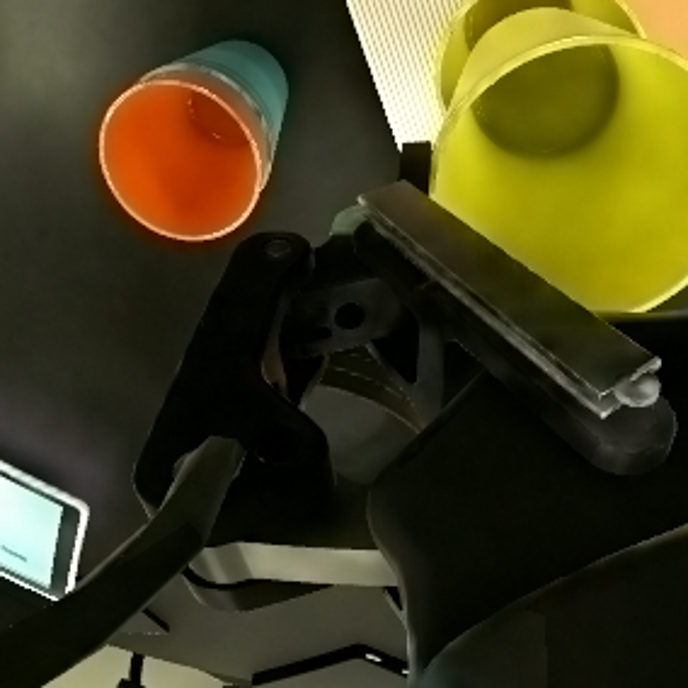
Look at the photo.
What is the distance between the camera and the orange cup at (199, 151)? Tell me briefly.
It's 33.9cm away.

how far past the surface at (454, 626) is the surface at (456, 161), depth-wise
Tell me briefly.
My estimate is 11.7cm.

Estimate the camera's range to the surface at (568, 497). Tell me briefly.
I'd say 7.0cm.

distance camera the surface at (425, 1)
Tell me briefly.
About 26.7cm from the camera.

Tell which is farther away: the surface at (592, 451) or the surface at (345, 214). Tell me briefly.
The surface at (345, 214) is the more distant one.

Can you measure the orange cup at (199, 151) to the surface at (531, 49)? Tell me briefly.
25.2cm

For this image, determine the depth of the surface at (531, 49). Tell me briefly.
That's 12.0cm.

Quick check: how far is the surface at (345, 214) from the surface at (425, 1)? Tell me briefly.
Roughly 19.3cm.

